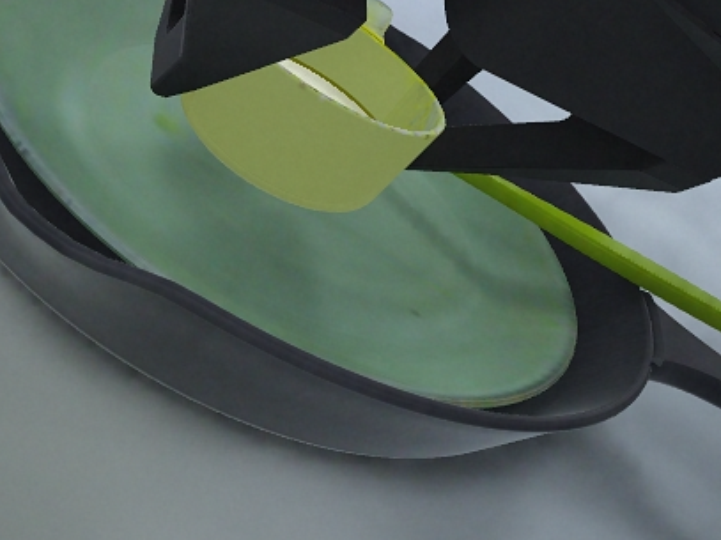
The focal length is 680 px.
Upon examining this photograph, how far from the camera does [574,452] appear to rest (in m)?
0.187

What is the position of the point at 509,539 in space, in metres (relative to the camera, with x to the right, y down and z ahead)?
(0.032, 0.058, 0.149)

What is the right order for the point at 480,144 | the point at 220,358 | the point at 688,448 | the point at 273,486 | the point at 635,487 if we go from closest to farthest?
the point at 220,358 → the point at 273,486 → the point at 480,144 → the point at 635,487 → the point at 688,448

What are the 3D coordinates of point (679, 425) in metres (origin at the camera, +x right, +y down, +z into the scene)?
(0.111, 0.054, 0.236)

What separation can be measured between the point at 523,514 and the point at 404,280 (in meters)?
0.066

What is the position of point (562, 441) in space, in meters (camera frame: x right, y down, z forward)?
(0.056, 0.047, 0.188)

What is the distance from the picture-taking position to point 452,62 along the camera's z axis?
15.7 centimetres

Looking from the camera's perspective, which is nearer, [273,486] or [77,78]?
[273,486]

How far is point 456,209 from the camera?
242 millimetres

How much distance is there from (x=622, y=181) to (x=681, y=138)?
0.067 feet

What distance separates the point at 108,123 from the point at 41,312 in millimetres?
58

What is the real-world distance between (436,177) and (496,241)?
3.6 cm

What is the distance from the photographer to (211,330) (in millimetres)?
97

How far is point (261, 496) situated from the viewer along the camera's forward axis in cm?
12.2

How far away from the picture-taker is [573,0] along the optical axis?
7.4 cm

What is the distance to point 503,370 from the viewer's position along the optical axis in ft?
0.543

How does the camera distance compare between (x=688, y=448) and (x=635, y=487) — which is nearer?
(x=635, y=487)

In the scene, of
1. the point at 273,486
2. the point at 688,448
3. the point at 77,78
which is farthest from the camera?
the point at 688,448

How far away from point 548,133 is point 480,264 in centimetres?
9.1

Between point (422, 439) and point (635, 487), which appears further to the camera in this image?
point (635, 487)

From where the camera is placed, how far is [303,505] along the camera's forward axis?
125mm

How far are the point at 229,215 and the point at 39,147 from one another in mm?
47

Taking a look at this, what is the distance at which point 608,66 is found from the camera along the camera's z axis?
0.089 m
